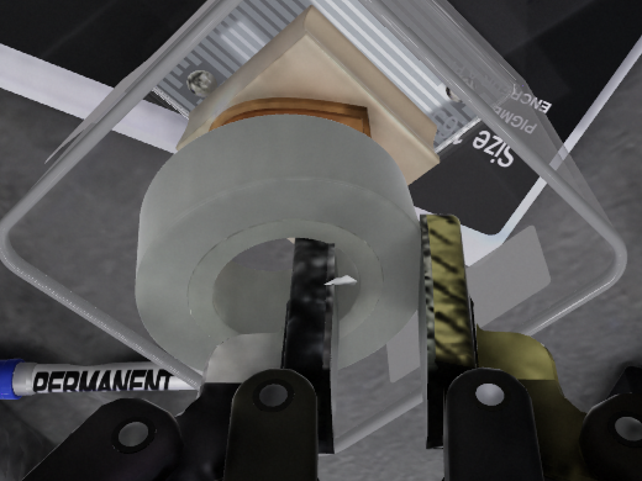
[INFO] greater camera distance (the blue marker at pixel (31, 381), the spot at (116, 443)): the blue marker at pixel (31, 381)
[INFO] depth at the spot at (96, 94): 0.244 m
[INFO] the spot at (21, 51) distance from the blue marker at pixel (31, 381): 0.146 m
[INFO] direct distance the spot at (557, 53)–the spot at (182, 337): 0.131 m
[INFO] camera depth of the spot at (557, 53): 0.224 m
